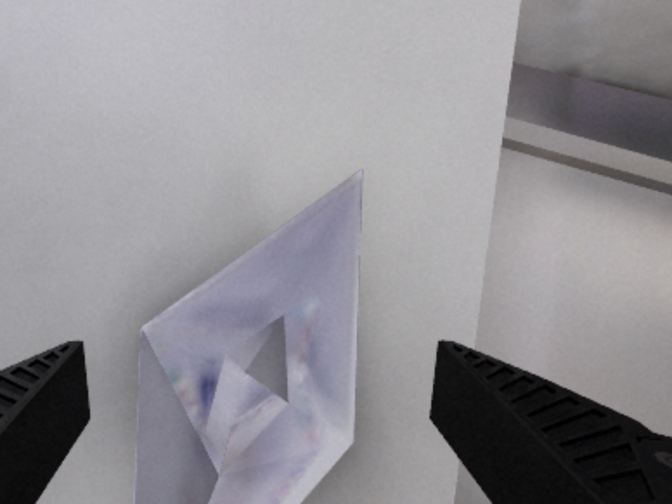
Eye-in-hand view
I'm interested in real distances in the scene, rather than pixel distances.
What is the direct line distance between the spot at 605,430 and the spot at 489,449? A rough figure will do.
Roughly 1 inch.
Is the spot at 345,343 less than 9 inches away from where the picture was taken? (Y/N)
Y
Let me know the depth of the spot at 489,449. A rough figure will do.
Roughly 4 inches from the viewpoint.
What's the camera depth reading for the spot at 338,381? A rough figure will do.
About 7 inches from the camera.
Can you tell how far the spot at 586,444 is from the camera? A rough figure will do.
Around 4 inches.
